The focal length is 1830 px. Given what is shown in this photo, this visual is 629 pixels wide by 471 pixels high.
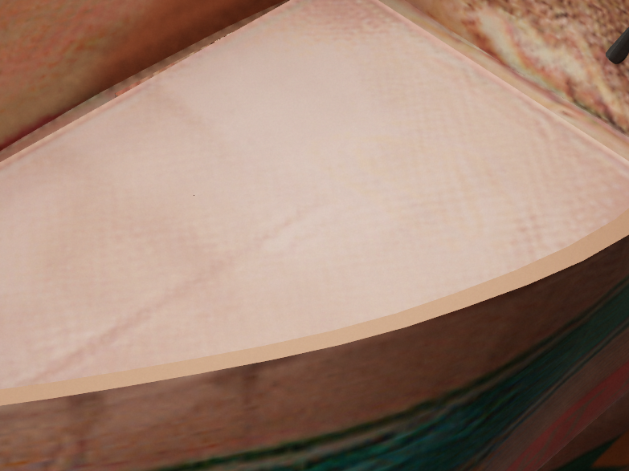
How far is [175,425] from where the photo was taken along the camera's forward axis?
0.342m

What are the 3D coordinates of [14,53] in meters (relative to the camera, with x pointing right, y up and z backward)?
(-0.122, 0.074, -0.745)

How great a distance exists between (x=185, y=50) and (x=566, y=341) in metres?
0.442

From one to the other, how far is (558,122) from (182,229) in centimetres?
16.2

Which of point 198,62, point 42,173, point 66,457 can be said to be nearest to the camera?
point 66,457

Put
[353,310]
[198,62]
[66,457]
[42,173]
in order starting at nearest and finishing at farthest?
[66,457] → [353,310] → [42,173] → [198,62]

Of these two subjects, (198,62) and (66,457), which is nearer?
(66,457)

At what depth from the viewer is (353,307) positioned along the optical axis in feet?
2.198

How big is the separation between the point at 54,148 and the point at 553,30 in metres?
0.215

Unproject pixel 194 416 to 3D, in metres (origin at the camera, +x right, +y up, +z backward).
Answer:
(-0.022, -0.034, -0.342)

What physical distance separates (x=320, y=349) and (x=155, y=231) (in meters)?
0.361

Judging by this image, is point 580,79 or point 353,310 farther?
point 580,79

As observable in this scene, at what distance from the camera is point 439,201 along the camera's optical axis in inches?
27.97

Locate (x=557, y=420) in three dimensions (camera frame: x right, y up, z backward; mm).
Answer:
(58, -44, -439)

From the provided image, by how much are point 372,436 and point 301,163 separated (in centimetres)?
37.0

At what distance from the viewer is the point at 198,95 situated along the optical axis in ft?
2.475

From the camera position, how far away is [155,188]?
2.343 feet

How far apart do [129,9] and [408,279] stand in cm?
18.3

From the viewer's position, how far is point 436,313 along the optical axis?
1.153 feet

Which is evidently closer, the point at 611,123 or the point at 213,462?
the point at 213,462

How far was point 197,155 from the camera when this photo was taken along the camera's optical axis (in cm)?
72.8

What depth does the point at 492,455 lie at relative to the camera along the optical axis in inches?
15.77

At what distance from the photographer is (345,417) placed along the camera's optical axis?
0.355 m
